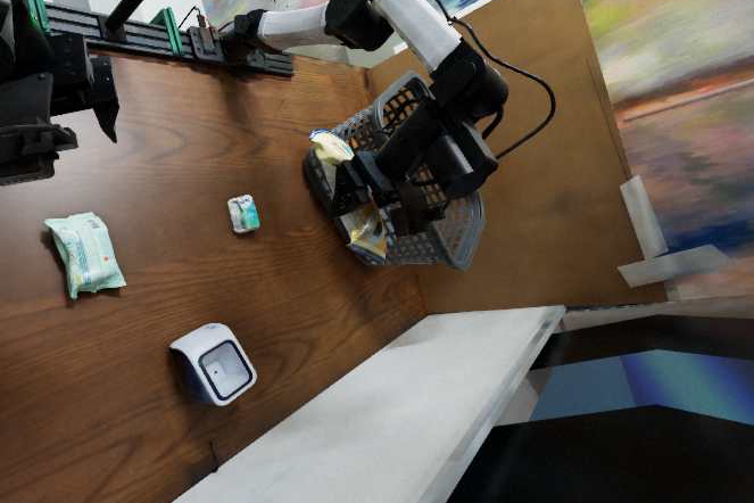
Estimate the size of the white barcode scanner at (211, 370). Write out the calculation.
Actual span ≈ 13.5 cm
Endpoints: (190, 332), (229, 401)
Span in pixels = sqrt((229 - 190)^2 + (401 - 332)^2) = 79 px
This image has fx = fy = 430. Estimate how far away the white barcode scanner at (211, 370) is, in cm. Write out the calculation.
Distance from the camera = focal length * actual span / span in pixels = 430 * 13.5 / 79 = 73.5 cm
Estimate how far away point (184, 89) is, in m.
0.853
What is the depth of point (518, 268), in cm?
114.5
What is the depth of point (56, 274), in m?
0.608
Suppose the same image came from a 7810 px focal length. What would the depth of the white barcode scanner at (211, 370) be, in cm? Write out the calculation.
Distance from the camera = focal length * actual span / span in pixels = 7810 * 13.5 / 79 = 1334.6 cm
